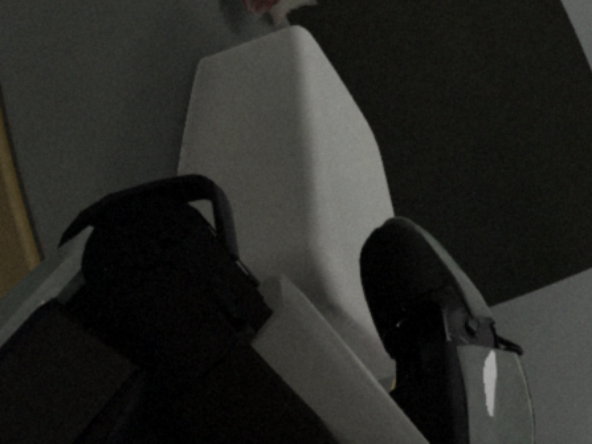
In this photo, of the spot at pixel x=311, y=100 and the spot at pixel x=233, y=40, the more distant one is the spot at pixel x=233, y=40.
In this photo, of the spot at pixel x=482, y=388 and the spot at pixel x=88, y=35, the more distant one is the spot at pixel x=88, y=35.
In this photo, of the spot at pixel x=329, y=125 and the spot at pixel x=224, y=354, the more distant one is the spot at pixel x=329, y=125.
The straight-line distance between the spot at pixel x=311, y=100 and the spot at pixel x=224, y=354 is 27 centimeters.
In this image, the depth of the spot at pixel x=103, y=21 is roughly 26 centimeters.
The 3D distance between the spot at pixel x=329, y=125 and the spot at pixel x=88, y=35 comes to 17 centimeters.
